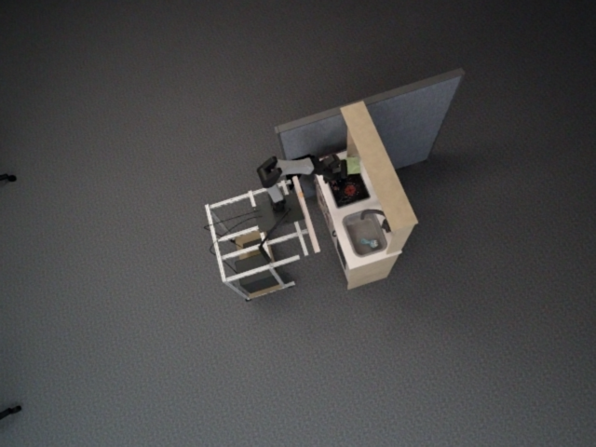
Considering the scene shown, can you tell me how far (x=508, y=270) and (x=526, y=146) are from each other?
3.140ft

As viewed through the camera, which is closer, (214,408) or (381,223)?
(381,223)

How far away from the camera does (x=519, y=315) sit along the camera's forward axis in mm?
2388

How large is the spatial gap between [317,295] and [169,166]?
155.1 centimetres

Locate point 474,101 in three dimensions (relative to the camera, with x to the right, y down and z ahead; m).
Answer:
(1.365, -0.947, 2.955)

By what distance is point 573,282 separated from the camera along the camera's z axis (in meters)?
2.42

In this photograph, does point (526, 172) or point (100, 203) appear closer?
point (526, 172)

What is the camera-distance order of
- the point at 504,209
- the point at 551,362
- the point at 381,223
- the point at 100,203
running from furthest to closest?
the point at 100,203
the point at 504,209
the point at 551,362
the point at 381,223

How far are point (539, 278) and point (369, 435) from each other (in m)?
1.45

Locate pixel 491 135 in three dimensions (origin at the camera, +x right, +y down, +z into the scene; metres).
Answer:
(1.435, -0.654, 2.838)

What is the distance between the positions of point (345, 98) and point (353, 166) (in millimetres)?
1174

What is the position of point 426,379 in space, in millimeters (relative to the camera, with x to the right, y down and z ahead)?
(781, 945, 2315)

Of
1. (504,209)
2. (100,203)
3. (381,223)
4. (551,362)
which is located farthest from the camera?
(100,203)

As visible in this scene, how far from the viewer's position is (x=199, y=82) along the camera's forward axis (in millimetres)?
3294

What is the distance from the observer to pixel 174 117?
318.9cm

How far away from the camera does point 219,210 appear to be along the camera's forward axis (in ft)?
9.35

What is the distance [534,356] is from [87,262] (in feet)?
10.04

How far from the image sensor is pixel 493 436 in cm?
217.9

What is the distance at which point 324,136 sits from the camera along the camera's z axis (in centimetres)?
213.9

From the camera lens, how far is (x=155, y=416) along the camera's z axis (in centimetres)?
239.6

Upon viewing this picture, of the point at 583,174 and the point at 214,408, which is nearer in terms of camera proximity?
the point at 214,408

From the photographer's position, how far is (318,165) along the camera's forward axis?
181.4cm

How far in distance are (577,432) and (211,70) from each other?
11.861 ft
